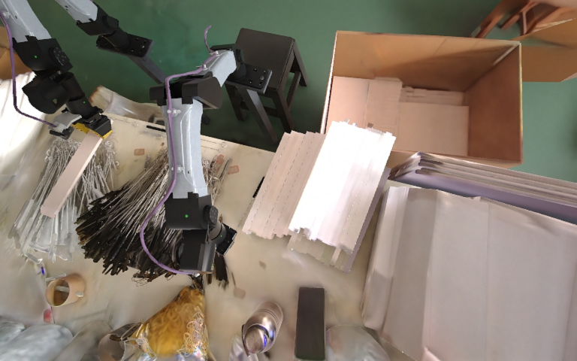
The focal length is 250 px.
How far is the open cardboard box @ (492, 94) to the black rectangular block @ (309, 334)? Around 1038mm
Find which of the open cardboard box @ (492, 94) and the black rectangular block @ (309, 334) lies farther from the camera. The open cardboard box
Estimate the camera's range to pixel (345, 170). Around 648mm
